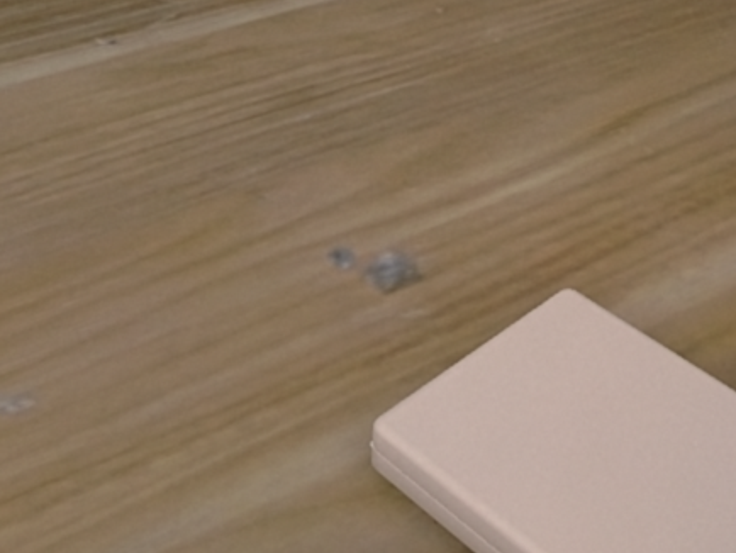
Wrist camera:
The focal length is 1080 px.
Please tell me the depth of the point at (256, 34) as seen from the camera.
0.350 m

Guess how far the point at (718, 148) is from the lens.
0.308 m

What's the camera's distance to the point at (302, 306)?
0.253 m

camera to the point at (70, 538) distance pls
0.201 m

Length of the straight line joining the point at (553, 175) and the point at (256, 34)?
0.113 m

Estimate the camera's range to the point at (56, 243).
0.268 m

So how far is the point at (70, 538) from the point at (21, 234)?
0.096 m

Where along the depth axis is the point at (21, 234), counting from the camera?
0.270 m

